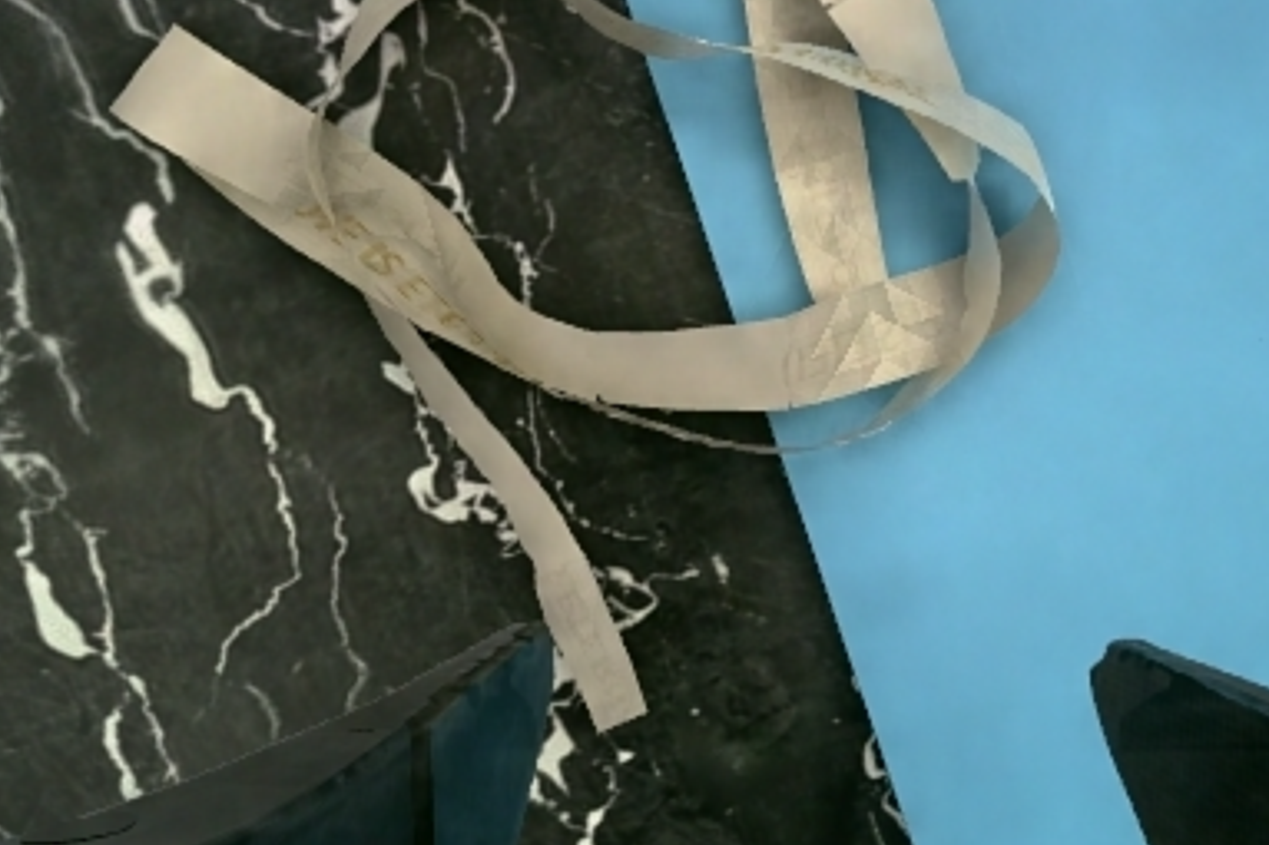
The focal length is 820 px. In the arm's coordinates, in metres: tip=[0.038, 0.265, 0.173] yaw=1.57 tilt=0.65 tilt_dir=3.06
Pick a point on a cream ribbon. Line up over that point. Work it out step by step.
Cream ribbon: pixel (422, 270)
Going straight down, the gripper lands at: (763, 516)
Offset right in the image ≈ -0.086 m
Offset up in the image ≈ 0.063 m
Image right, in the arm's axes = (cos(yaw), sin(yaw)) = (cos(1.57), sin(1.57)) = (0.001, 1.000)
Image up, in the arm's axes = (-sin(yaw), cos(yaw)) = (-1.000, 0.001)
Move = offset right × image right + offset up × image up = -0.086 × (0.001, 1.000) + 0.063 × (-1.000, 0.001) = (-0.063, -0.086) m
Target = tip + move = (0.038, 0.265) + (-0.063, -0.086) = (-0.025, 0.179) m
Distance to move = √((-0.063)² + (-0.086)²) = 0.107 m
Lined up already (within 0.02 m)? 0.107 ≥ 0.02, so no
